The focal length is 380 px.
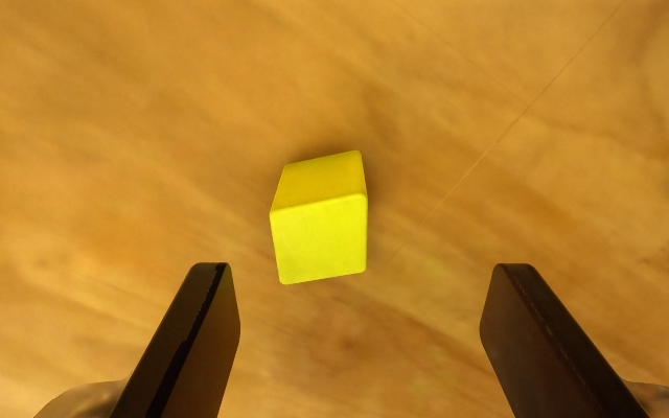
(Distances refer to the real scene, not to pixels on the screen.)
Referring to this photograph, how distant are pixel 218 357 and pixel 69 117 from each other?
11.0 cm

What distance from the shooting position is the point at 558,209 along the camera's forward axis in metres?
0.147

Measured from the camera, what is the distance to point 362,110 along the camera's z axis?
0.421 ft

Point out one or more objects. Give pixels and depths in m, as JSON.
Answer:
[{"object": "yellow block", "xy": [337, 210], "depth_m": 0.108}]

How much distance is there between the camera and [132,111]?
0.129 meters

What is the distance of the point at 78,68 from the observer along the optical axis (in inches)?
4.83

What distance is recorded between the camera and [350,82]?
124 millimetres

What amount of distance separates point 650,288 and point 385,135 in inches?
5.49

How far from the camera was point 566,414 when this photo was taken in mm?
54

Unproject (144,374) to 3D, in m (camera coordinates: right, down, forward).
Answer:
(-0.026, 0.023, 0.053)

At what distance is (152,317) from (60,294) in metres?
0.041

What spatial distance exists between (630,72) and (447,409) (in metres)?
0.181

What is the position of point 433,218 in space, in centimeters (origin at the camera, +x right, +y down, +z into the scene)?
(3.9, 0.4, 14.9)

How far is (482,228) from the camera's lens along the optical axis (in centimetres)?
15.1

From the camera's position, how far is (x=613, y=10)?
0.371 ft

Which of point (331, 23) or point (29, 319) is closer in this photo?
point (331, 23)

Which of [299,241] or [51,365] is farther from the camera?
[51,365]

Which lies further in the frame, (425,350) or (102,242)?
(425,350)
